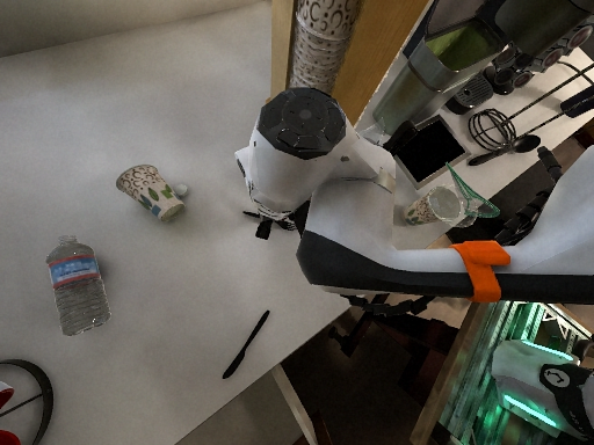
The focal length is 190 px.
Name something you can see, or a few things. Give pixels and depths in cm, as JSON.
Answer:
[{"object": "bin", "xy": [432, 80], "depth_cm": 44.8}, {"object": "clear zip bag", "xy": [441, 208], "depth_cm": 42.5}, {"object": "patterned paper cup", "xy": [146, 183], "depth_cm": 39.8}, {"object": "clear plastic bottle", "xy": [75, 281], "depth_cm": 35.0}]

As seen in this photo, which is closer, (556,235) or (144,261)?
(556,235)

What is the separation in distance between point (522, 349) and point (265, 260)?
0.676m

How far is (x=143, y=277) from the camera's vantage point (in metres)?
0.418

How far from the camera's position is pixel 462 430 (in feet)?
1.448

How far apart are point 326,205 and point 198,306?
15.70 inches

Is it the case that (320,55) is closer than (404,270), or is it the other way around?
(404,270)

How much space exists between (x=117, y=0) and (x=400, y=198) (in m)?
0.980

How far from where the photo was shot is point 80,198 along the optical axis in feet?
1.436

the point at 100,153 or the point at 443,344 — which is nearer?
the point at 100,153

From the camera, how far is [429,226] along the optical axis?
562 mm

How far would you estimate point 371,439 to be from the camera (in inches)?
44.75

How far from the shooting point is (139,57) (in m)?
0.554

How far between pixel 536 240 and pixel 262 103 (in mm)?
651

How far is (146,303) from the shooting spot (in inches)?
16.02

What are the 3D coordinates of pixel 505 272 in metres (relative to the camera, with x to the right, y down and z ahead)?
(0.142, 0.035, 0.127)

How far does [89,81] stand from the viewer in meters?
0.512

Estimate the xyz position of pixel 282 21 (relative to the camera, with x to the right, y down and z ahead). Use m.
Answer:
(-0.023, -0.315, 0.291)
